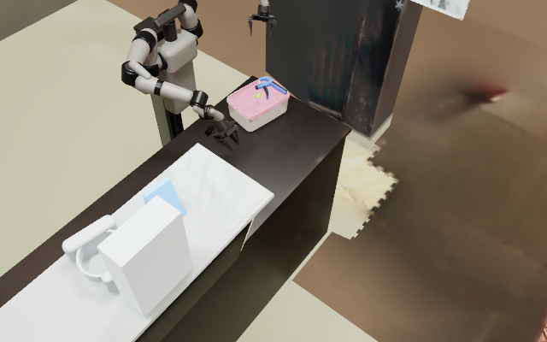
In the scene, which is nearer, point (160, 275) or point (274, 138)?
point (160, 275)

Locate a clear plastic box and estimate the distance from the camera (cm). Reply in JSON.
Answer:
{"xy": [246, 123], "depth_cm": 224.6}

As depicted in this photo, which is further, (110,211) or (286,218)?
(286,218)

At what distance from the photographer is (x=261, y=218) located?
1988 mm

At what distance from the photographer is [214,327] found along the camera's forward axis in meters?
2.169

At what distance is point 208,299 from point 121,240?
32.03 inches

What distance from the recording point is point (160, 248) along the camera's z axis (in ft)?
4.140

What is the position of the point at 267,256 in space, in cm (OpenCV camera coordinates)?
(-2.6, 40.2, 228.7)

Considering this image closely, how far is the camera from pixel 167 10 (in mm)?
2118

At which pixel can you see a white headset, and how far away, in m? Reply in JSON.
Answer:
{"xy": [97, 231], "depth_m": 1.472}

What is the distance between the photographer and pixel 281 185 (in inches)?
82.47

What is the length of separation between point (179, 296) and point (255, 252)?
0.586 meters

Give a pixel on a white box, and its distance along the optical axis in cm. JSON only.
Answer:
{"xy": [155, 272], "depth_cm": 130.4}

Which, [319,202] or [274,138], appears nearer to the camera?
[274,138]

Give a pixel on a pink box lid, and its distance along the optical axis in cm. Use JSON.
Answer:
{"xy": [245, 96], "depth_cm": 228.4}

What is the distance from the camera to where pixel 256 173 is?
84.11 inches

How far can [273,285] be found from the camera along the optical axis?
8.549ft

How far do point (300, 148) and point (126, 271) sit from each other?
1204 mm

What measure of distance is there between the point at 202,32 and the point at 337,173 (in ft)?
3.211

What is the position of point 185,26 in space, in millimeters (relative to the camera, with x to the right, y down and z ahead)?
(-408, -672, 2276)

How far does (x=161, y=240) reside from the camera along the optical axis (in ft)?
4.098
